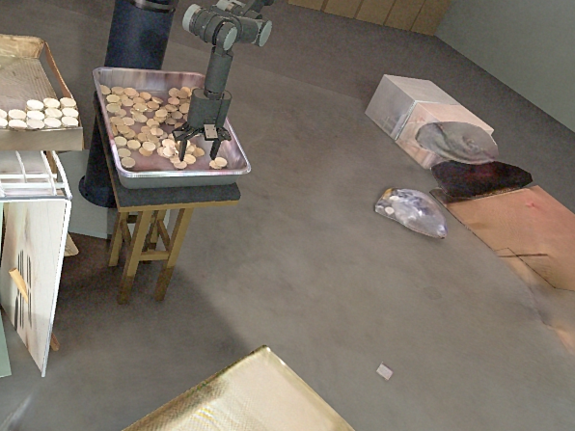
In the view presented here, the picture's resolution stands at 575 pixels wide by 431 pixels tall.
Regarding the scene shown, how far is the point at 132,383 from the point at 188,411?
2.513 feet

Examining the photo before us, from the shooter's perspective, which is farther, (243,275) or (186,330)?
(243,275)

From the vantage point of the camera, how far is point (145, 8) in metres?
1.511

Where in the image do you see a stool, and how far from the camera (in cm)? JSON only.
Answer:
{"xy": [181, 195], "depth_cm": 129.7}

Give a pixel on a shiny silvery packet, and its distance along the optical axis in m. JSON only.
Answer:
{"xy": [405, 201], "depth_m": 2.676}

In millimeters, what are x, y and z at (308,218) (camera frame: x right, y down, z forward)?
(96, 13, 2401)

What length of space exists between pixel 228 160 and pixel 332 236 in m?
1.034

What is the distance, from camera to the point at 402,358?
1916mm

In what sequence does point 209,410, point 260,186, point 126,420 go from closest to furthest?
point 209,410 < point 126,420 < point 260,186

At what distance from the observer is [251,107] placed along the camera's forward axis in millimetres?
3098

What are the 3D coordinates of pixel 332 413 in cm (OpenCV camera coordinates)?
(7.3, 32.0, 84.1)

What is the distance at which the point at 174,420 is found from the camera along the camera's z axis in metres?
0.740

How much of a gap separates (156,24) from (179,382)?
1.064 meters

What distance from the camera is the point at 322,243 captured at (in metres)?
2.289

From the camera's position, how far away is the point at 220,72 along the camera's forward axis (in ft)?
3.585

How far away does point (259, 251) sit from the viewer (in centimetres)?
209.0

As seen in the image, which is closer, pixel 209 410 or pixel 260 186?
pixel 209 410

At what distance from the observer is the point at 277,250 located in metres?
2.137

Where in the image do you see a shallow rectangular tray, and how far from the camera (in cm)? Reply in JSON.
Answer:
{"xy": [161, 175], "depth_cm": 122.4}

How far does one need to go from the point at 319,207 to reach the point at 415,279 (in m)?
0.556
